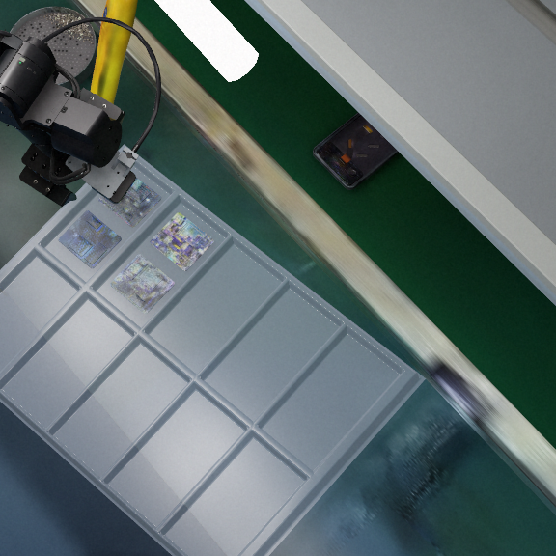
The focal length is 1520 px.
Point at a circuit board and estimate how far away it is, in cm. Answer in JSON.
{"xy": [130, 281], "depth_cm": 198.2}
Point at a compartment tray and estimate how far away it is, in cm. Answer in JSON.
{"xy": [184, 375], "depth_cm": 191.0}
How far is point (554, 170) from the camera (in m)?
1.433
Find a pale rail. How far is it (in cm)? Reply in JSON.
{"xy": [289, 193], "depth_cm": 200.3}
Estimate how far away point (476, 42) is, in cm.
149.7
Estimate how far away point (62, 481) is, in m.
2.755
